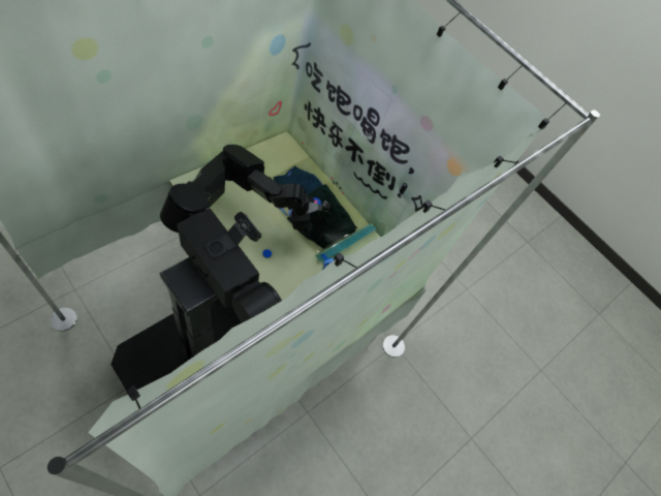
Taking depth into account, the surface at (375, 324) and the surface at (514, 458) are 1.22 meters apart.
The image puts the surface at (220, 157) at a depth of 1.77 meters.
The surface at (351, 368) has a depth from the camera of 2.60 meters.
